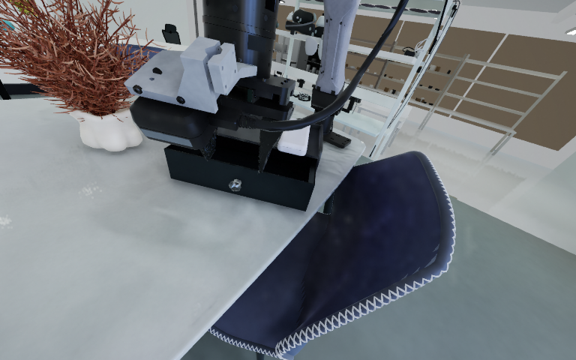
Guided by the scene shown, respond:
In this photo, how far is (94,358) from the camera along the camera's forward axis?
0.146 m

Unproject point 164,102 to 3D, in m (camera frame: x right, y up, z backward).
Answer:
(-0.071, 0.045, -0.108)

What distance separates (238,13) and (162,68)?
65 millimetres

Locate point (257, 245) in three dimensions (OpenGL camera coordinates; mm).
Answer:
(-40, -87, -249)

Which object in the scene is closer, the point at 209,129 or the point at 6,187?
the point at 209,129

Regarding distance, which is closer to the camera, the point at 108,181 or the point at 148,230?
the point at 148,230

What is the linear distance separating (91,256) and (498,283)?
186.7 cm

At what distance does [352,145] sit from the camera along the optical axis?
0.580 metres

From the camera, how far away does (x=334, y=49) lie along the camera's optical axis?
38.0 cm

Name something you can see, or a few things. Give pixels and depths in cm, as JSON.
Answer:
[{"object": "reddish-brown artificial plant", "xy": [66, 85], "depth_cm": 27.7}, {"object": "white vase", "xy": [94, 127], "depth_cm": 31.2}]

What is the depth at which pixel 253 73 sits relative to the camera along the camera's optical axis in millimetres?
143

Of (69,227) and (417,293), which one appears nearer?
(69,227)

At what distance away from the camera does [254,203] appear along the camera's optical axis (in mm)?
309

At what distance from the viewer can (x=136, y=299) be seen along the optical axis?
0.180 m

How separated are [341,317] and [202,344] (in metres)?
0.750

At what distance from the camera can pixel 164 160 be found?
35.5cm

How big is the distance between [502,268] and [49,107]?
228.9cm

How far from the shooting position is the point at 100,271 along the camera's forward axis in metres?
0.193
